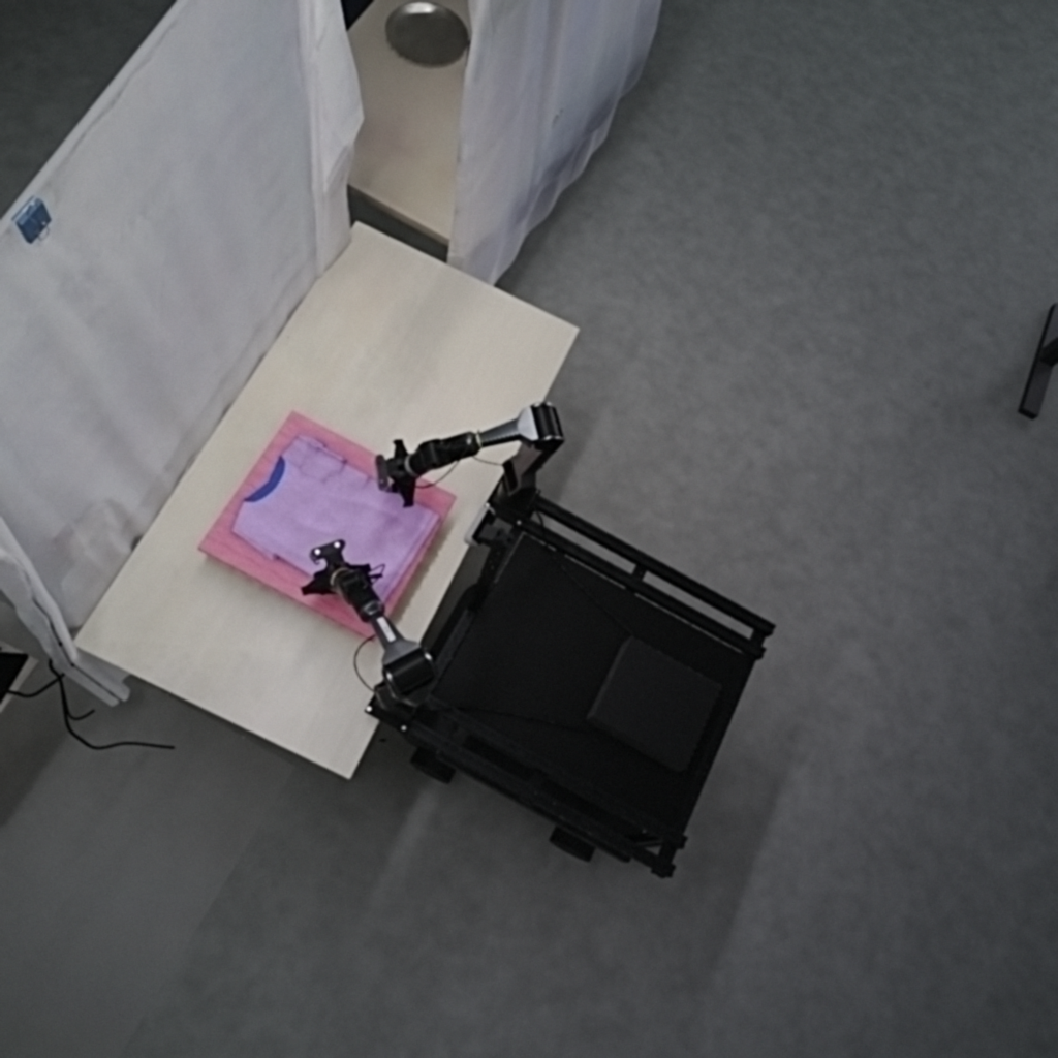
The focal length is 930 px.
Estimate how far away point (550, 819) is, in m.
2.704
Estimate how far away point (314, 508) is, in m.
2.264
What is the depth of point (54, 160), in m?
1.439
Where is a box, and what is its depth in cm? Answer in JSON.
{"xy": [643, 690], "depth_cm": 228.1}
